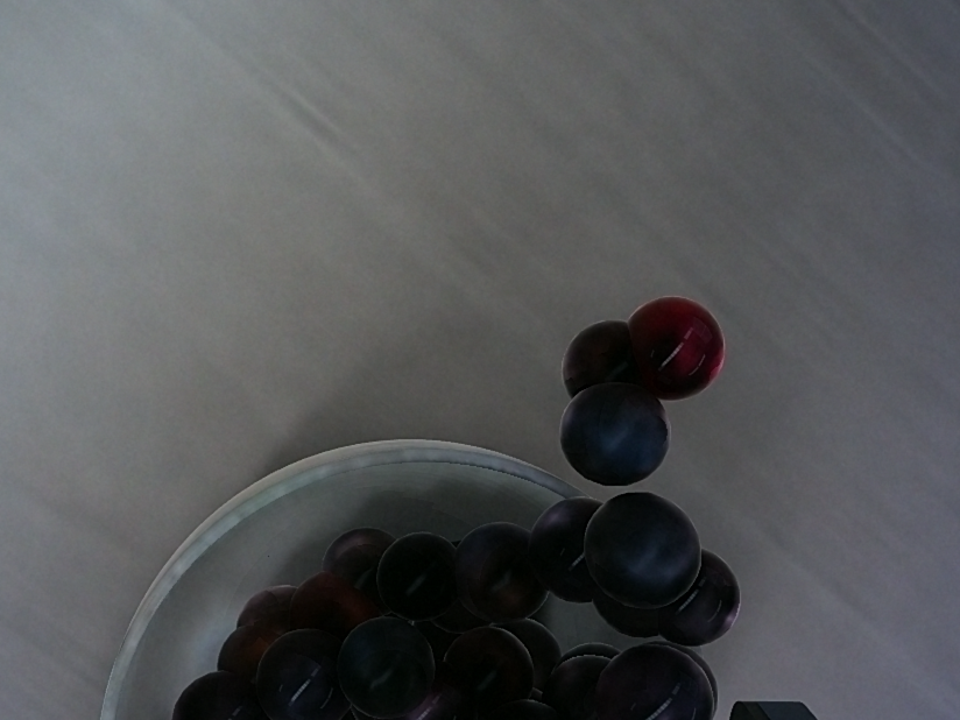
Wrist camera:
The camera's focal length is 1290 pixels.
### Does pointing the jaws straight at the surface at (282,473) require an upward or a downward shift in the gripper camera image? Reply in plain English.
The gripper, to aim squarely at the surface at (282,473), must move in the image up.

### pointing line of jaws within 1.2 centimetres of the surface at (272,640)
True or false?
False

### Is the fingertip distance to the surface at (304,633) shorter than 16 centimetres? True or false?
True

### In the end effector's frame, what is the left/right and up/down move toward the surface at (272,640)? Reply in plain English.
The in-plane displacement from the gripper axis to the surface at (272,640) amounts to 1.5 centimetres to the left and 2.4 centimetres down.

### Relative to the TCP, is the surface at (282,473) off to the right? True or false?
False

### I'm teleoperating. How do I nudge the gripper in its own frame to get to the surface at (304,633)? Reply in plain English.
Measured from the fingertips in the gripper's own frame, the surface at (304,633) lies 0.8 centimetres to the left, 1.9 centimetres down and 9.2 centimetres forward.

